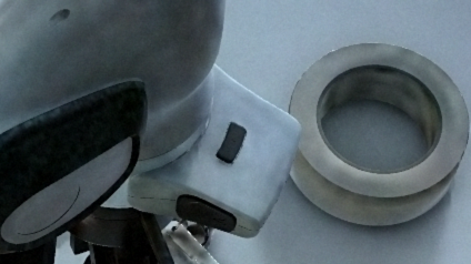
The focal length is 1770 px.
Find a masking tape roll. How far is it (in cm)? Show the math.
Position in the image: (414, 188)
Opposite edges: (376, 42), (382, 225)
Size in the image = √((382 − 376)² + (225 − 42)²) = 183 px
Actual size ≈ 12.1 cm
Depth = focal length × actual size / size in the image = 1770 × 12.1 / 183 = 117.0 cm
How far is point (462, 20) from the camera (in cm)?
120.4
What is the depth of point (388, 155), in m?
1.16
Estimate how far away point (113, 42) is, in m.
0.72
